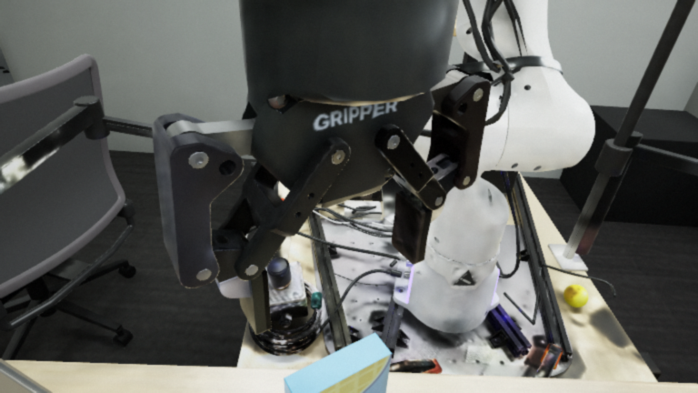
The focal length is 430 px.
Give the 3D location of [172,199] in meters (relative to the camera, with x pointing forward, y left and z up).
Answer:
(0.138, 0.057, -0.001)

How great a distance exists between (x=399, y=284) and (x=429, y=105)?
24.55 inches

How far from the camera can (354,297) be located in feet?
2.582

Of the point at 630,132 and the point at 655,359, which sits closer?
the point at 630,132

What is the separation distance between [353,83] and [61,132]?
2.179ft

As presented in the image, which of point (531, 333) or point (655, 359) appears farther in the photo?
point (655, 359)

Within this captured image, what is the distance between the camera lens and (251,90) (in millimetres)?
148

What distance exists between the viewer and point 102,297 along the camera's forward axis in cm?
179.5

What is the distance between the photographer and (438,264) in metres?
0.653

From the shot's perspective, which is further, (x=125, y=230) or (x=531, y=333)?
(x=125, y=230)

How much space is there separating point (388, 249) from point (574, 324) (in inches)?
14.57

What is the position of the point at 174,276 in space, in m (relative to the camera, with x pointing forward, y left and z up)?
(1.913, 0.779, -0.356)

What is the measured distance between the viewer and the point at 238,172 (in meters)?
0.144

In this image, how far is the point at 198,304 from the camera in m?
1.785

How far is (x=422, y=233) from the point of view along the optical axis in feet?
0.746

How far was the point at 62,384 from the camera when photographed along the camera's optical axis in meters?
0.388

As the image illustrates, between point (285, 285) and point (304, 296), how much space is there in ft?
0.115
